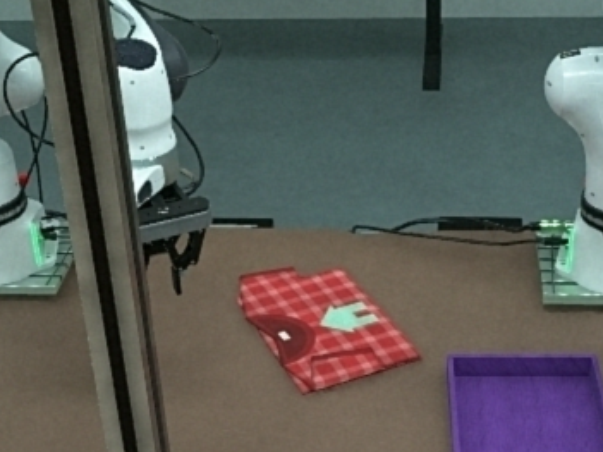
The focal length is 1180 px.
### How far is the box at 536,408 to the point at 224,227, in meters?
0.75 meters.

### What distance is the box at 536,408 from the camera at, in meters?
1.69 meters.

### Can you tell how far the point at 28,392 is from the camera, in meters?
1.79 meters.

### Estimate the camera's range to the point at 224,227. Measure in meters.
2.20 meters.

